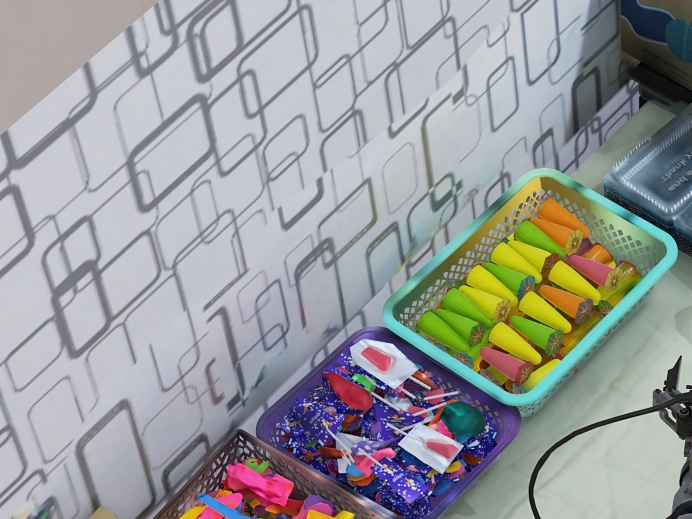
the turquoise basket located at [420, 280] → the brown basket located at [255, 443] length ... 0.30 m
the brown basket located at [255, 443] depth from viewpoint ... 2.83 m
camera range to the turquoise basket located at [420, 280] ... 2.94 m
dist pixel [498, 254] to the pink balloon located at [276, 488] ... 0.42 m
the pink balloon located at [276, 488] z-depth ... 2.78 m
